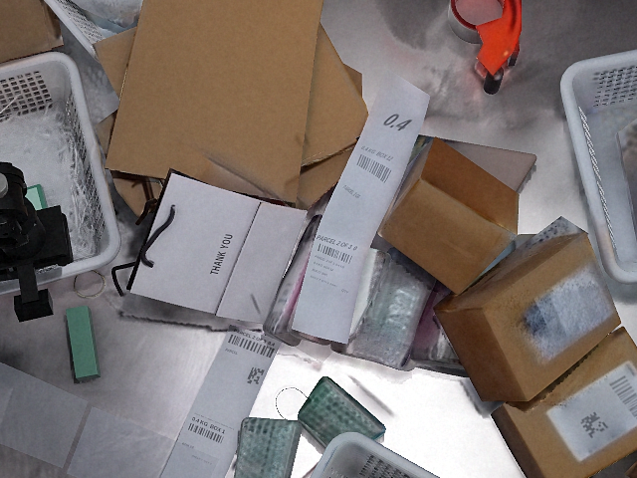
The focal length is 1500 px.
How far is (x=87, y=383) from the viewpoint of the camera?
2.051 m

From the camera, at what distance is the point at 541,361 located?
1888mm

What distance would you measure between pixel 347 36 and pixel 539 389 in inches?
23.69

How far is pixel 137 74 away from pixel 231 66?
126 mm

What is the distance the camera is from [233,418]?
2.035 meters

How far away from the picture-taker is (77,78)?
6.666 ft

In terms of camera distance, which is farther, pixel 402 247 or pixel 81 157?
pixel 81 157

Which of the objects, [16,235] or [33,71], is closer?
[16,235]

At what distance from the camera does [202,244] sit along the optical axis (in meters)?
1.954

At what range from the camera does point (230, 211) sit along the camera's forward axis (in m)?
1.953

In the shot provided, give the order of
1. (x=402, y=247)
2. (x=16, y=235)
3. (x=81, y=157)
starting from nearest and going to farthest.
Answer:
1. (x=16, y=235)
2. (x=402, y=247)
3. (x=81, y=157)

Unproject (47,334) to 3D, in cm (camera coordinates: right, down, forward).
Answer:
(-37.5, 13.1, 206.8)

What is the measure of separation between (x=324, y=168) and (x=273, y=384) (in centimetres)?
30.4

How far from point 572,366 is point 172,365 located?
1.776 feet

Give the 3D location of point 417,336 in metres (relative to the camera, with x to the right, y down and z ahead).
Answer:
(0.131, 0.128, 1.979)

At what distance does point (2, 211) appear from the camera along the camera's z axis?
5.554 feet

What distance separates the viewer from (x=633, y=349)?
1.940 m
